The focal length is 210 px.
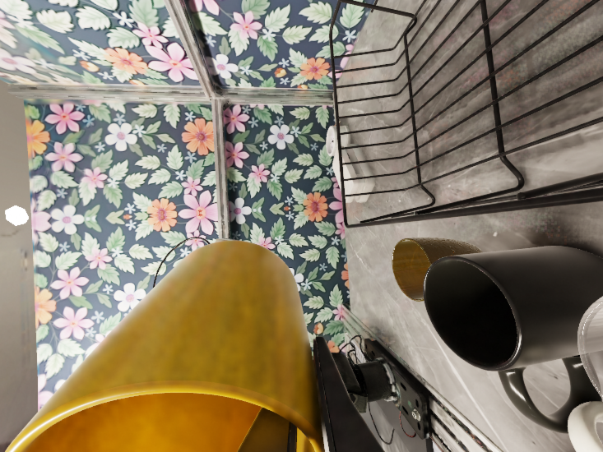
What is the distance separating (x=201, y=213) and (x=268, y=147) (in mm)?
318

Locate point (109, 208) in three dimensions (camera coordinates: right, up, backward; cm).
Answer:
(-60.0, 5.4, -66.2)

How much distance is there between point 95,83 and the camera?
0.628 metres

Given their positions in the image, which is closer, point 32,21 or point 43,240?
point 32,21

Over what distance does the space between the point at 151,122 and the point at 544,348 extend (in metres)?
0.934

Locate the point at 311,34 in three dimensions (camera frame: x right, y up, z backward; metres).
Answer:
(0.023, 0.470, -0.531)

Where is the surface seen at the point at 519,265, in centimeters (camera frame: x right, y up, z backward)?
(15.1, -2.8, -15.0)

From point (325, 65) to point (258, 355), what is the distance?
765 millimetres

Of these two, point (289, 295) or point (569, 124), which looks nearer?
point (289, 295)

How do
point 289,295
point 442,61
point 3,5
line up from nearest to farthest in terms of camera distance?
point 289,295 < point 442,61 < point 3,5

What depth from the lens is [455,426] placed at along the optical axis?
30.1 cm

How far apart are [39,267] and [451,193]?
1052mm

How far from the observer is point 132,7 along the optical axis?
17.12 inches

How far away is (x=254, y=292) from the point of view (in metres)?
0.081

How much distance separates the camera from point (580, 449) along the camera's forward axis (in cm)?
12.3

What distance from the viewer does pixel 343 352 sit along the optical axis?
2.465 ft

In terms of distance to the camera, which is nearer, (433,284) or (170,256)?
(433,284)

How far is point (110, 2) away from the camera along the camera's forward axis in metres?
0.422

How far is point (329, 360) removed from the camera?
0.254 feet

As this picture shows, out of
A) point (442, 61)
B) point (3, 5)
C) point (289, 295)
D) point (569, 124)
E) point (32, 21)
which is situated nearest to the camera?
point (289, 295)

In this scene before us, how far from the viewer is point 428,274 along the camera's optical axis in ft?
0.652

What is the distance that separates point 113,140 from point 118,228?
0.280 metres

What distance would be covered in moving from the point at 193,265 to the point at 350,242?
590 mm
